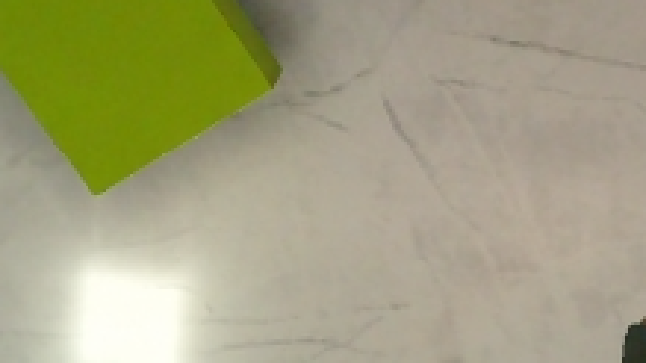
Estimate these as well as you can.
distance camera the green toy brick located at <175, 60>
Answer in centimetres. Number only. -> 20.2
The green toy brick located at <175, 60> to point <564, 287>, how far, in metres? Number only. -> 0.070
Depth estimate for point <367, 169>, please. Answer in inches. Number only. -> 8.6
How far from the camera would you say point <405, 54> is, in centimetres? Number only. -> 21.2
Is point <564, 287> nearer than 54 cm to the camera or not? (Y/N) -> Y
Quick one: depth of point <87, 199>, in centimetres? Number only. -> 22.7
